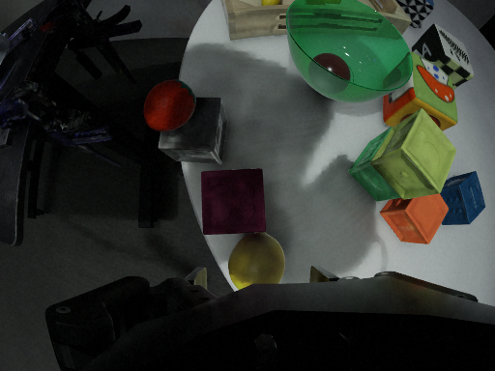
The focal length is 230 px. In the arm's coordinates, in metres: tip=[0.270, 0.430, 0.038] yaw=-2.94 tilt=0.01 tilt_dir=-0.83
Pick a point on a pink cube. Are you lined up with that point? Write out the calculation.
Pink cube: pixel (240, 198)
Going straight down, the gripper lands at: (257, 270)
Gap right in the image ~ -0.014 m
Gap up in the image ~ 0.061 m
Image right, in the arm's axes = (cos(yaw), sin(yaw)) = (cos(-2.94), sin(-2.94)) = (-0.980, -0.200)
Image up, in the arm's axes = (-sin(yaw), cos(yaw)) = (0.200, -0.980)
Move = gap right * image right + gap up * image up = -0.014 * (-0.980, -0.200) + 0.061 * (0.200, -0.980) = (0.026, -0.057) m
New position = tip + move = (0.270, 0.430) + (0.026, -0.057) = (0.296, 0.373) m
Length of the move = sqrt(0.026**2 + (-0.057)**2) = 0.063 m
Lined up (within 0.02 m)? 0.063 >= 0.02, so no
